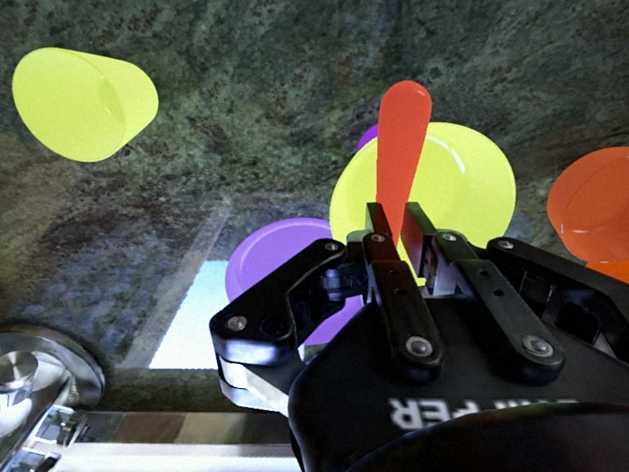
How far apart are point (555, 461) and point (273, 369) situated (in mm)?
62

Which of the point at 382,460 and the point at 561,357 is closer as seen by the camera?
the point at 382,460

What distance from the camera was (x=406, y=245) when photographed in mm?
160

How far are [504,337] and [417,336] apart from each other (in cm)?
2.0

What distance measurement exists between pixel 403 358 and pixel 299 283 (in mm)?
41

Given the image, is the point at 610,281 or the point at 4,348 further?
the point at 4,348

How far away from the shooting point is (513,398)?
69 mm

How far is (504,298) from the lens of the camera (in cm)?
8.7

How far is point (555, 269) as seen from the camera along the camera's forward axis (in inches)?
4.13

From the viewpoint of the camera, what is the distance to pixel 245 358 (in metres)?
0.085

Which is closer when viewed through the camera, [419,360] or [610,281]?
[419,360]

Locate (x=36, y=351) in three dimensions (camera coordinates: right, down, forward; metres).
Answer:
(-0.378, 0.158, 0.448)

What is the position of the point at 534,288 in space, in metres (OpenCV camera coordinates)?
(0.078, 0.019, 0.118)

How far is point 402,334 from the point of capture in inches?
3.03

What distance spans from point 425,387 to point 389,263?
0.128 feet

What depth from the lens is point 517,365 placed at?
0.236ft

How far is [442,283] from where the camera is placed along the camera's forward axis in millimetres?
116

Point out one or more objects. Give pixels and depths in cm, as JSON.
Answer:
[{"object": "orange bowl", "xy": [608, 227], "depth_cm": 36.4}, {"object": "yellow cup", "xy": [69, 91], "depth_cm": 26.8}, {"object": "red-orange knife", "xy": [402, 106], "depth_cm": 14.0}]
